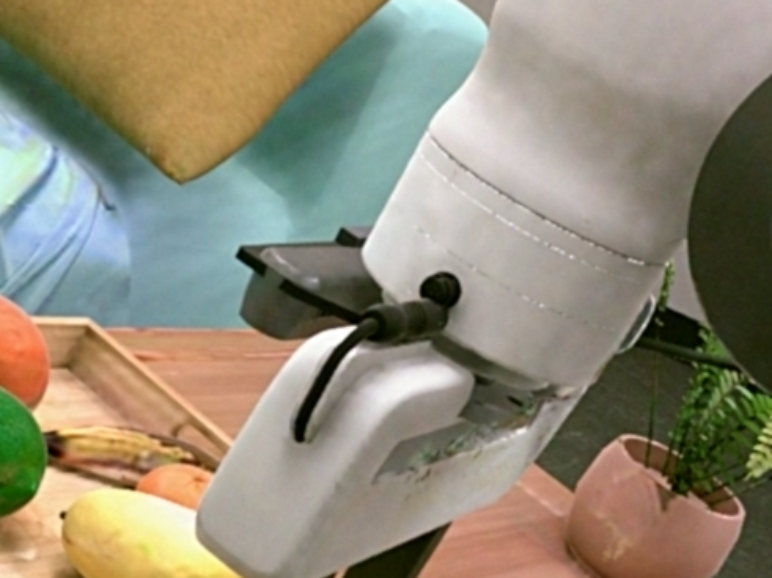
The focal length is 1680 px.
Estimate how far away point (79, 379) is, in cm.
105.4
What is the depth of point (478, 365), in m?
0.528
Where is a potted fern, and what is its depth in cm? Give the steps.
Pixel: (658, 528)
Edges: (613, 442), (743, 519)
Apparent size = sqrt((743 - 613)**2 + (519 - 442)**2) = 151 px
True size ~ 10.5 cm
Depth = focal length * true size / apparent size = 1680 * 10.5 / 151 = 116.8 cm
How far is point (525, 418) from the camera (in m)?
0.548
